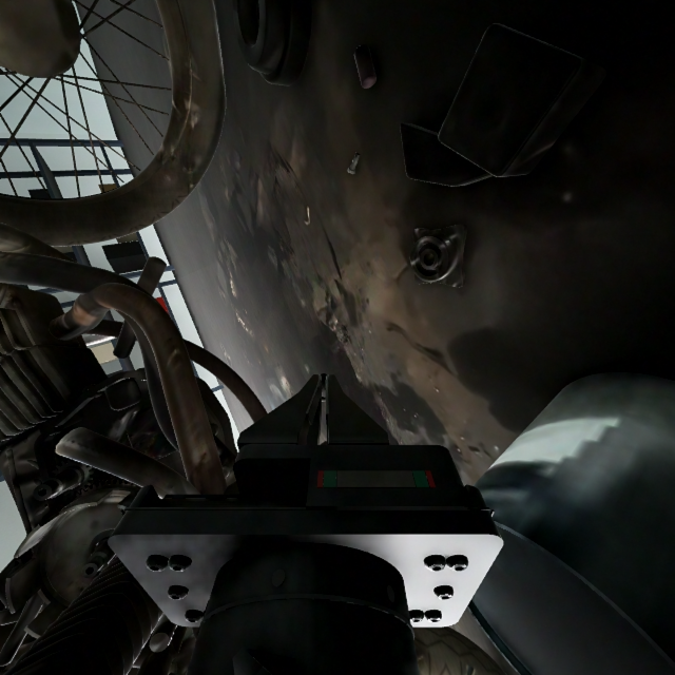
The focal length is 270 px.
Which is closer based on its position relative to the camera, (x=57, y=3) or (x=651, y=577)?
(x=651, y=577)

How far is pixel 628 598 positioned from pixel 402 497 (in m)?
0.078

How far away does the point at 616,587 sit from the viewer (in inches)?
3.28

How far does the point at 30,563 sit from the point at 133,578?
7.87 inches

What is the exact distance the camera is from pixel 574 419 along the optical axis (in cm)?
15.0

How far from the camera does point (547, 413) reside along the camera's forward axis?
17.1cm

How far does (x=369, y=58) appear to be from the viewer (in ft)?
0.784

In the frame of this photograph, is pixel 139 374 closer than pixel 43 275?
No

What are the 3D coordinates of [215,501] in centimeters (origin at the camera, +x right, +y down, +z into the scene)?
(-3.6, 4.8, 8.0)

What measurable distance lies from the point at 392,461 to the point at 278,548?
0.038 metres

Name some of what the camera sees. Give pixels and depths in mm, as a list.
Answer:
- small bearing plate (421, 263): 258 mm
- motorcycle exhaust (80, 316): 271 mm
- black rectangular block (509, 70): 142 mm
- small dark cylinder (362, 53): 238 mm

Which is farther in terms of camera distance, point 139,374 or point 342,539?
point 139,374

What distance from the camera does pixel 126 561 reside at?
7.5 centimetres

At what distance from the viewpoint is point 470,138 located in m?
0.167

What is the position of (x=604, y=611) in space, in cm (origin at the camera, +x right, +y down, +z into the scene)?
(8.7, 8.9, 8.8)

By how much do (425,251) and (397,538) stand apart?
0.233 m

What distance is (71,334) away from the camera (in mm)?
296

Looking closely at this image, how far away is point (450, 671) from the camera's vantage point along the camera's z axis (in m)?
0.335
